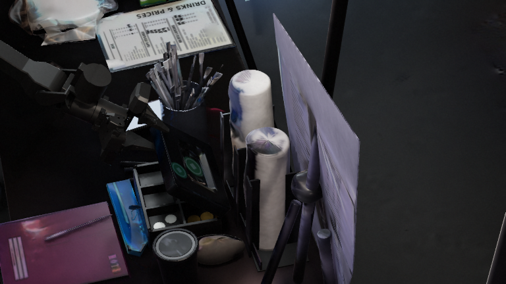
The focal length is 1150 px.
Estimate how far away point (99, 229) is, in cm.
240.6
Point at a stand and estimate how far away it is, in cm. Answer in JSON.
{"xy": [332, 229], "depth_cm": 205.2}
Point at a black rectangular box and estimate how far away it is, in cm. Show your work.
Location: (183, 163)
Opposite edges: (135, 194), (218, 169)
Span in pixels = sqrt((218 - 135)^2 + (194 - 169)^2) = 87 px
True span ≈ 18.3 cm
Distance from the camera = focal length * true span / span in pixels = 1150 * 18.3 / 87 = 241.9 cm
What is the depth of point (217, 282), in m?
2.318
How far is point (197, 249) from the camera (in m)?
2.240
